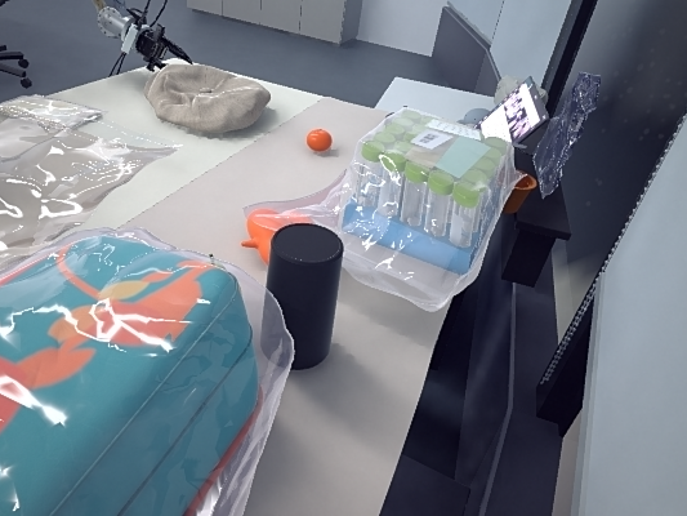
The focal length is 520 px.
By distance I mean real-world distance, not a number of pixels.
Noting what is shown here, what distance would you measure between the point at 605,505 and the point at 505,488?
45.4cm

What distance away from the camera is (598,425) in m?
0.477

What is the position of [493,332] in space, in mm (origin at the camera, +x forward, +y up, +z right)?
(1352, -192, 386)

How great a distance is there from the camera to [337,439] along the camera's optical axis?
436mm

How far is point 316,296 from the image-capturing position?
44.3 centimetres

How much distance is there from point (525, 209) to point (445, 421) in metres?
0.623

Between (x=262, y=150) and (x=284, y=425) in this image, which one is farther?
(x=262, y=150)

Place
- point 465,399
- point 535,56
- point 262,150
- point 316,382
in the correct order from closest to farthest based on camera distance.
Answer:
point 316,382 < point 262,150 < point 465,399 < point 535,56

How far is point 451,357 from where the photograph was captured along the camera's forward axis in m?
1.637

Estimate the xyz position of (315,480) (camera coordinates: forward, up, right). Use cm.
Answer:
(40.3, -17.3, -2.2)

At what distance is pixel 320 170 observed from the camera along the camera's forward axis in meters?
0.841

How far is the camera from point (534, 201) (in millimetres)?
1230

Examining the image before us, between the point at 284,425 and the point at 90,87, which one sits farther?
the point at 90,87

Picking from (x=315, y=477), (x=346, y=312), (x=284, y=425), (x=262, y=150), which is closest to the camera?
(x=315, y=477)

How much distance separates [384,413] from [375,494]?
0.257 ft

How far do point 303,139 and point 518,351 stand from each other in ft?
1.963

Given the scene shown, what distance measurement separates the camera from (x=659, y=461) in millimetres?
324

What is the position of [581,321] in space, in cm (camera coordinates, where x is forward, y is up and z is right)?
(82.6, -10.0, 37.5)

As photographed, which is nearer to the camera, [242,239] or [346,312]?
[346,312]

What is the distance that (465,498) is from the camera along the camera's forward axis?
1007 mm

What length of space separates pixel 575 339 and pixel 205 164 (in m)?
0.645

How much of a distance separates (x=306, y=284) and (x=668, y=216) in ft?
1.224

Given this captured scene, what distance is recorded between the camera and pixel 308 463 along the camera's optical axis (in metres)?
0.413
